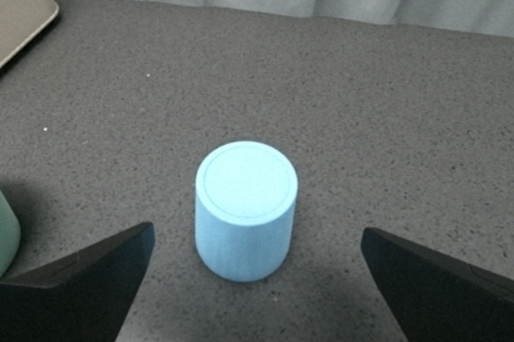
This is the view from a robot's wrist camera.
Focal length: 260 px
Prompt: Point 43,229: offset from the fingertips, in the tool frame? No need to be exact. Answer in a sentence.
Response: In the end effector's own frame, reaching point 43,229 takes a move of 17 centimetres to the left, 5 centimetres down and 9 centimetres forward.

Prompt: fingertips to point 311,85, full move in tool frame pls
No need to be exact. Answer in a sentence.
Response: Move the gripper 8 centimetres to the right, 6 centimetres up and 23 centimetres forward.

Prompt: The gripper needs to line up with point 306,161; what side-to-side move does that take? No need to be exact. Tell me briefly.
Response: About 6 centimetres to the right, I think.

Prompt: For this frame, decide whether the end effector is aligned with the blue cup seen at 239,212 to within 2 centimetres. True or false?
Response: True.

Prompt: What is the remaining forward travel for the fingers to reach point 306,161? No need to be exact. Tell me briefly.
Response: 15 centimetres in the pointing direction.

